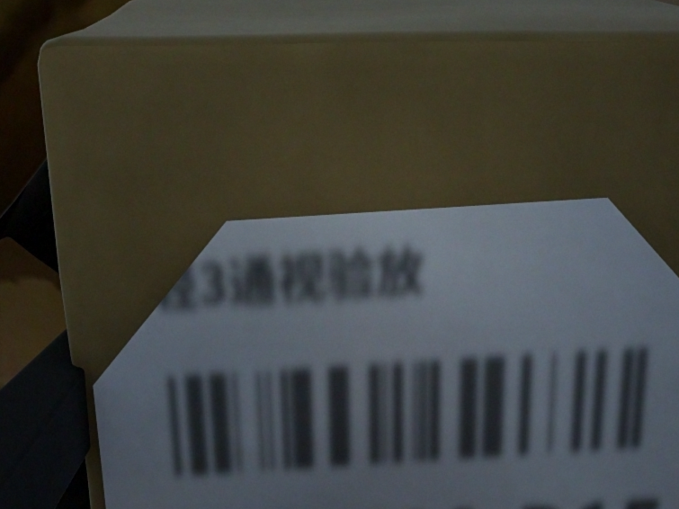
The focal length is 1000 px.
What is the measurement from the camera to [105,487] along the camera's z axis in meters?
0.107

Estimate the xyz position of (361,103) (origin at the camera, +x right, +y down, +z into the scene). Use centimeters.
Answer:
(0.2, -1.4, 9.5)

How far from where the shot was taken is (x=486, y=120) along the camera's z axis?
96mm

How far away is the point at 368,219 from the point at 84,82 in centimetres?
3.0

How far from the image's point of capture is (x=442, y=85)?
95 mm

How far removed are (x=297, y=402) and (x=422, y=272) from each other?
1.9cm

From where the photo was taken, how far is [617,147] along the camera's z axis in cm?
9.7

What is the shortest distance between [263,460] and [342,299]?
0.065 ft

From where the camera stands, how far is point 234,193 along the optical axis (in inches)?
3.86

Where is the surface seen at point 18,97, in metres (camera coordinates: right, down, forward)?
(-0.077, -0.038, 0.242)

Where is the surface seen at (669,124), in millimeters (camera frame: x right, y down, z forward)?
(32, -13, 96)

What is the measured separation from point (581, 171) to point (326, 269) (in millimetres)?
27

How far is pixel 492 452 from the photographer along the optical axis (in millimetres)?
106

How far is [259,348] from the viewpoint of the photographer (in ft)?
0.335

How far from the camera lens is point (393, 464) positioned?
10.6 centimetres

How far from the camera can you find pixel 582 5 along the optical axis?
0.419 feet

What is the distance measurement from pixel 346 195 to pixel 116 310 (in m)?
0.026
